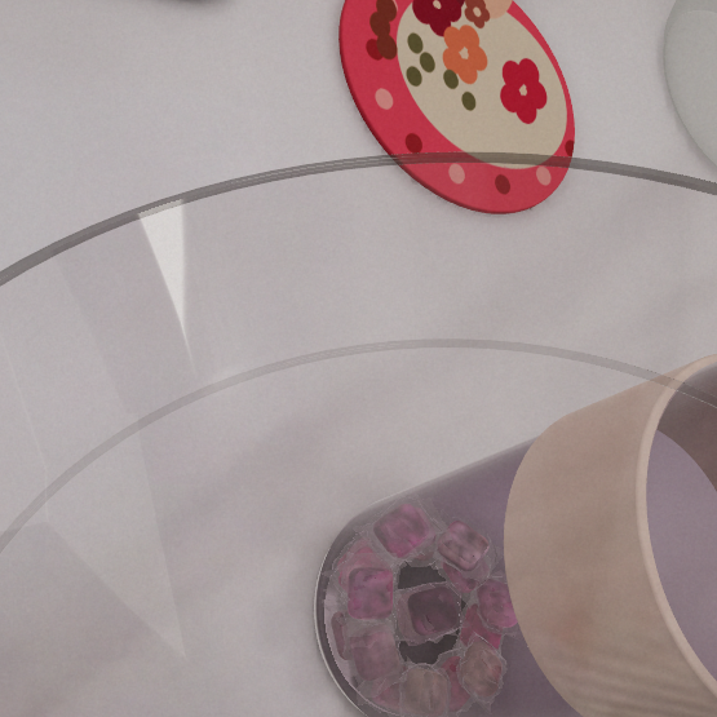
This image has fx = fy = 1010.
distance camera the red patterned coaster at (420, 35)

16 inches

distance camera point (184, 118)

14 inches

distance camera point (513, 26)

17 inches

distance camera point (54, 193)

12 inches

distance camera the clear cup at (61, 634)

4 inches

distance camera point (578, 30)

19 inches

